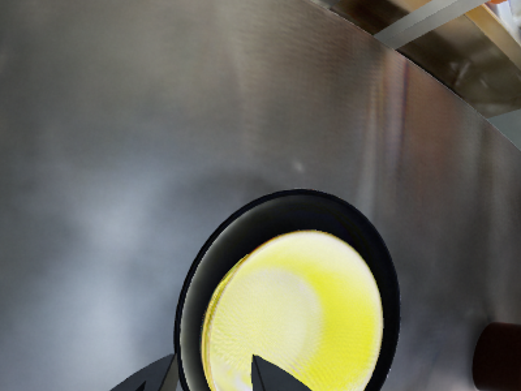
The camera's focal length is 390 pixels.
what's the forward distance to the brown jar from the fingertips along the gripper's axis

13.0 cm

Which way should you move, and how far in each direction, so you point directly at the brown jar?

30.1 cm right, 15.0 cm down

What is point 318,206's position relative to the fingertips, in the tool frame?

5.9 cm right, 1.4 cm up, 11.5 cm forward

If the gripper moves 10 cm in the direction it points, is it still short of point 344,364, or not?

no

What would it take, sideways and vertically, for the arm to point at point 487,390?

29.9 cm right, 20.6 cm down

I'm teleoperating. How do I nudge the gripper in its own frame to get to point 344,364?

7.8 cm right, 7.2 cm down, 7.5 cm forward

